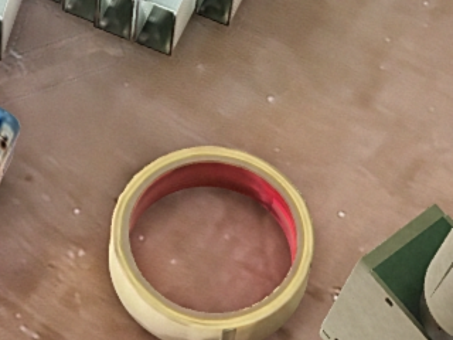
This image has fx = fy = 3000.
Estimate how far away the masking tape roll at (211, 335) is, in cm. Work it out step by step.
Physical size ≈ 9.1 cm
Edges: (111, 225), (309, 272)
Apparent size = √((309 - 111)² + (272 - 225)²) = 204 px
Distance from the camera = focal length · physical size / apparent size = 3000 · 9.1 / 204 = 133.8 cm
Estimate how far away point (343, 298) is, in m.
1.158
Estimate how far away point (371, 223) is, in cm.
137.7
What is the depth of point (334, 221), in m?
1.378
